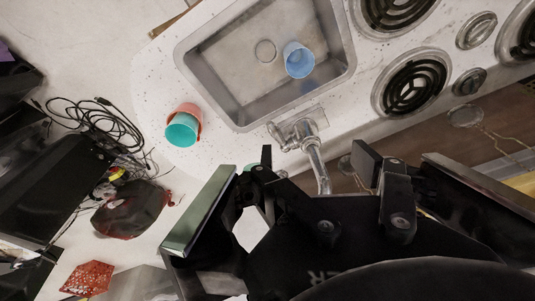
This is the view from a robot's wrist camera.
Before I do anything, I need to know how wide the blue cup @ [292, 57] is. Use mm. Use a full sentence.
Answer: The true width of the blue cup @ [292, 57] is 49 millimetres.
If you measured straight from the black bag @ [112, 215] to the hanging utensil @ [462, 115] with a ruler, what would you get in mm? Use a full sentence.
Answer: In the real scene, the black bag @ [112, 215] and the hanging utensil @ [462, 115] are separated by 1388 millimetres, point to point.
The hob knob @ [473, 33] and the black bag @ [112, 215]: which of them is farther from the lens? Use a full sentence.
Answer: Comparing how far the hob knob @ [473, 33] and the black bag @ [112, 215] are from the camera, the farther is the black bag.
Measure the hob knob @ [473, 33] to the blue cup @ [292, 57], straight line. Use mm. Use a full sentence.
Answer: The distance of the hob knob @ [473, 33] from the blue cup @ [292, 57] is about 275 millimetres.
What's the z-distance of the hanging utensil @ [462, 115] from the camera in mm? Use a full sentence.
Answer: The hanging utensil @ [462, 115] sits 332 millimetres from the camera.
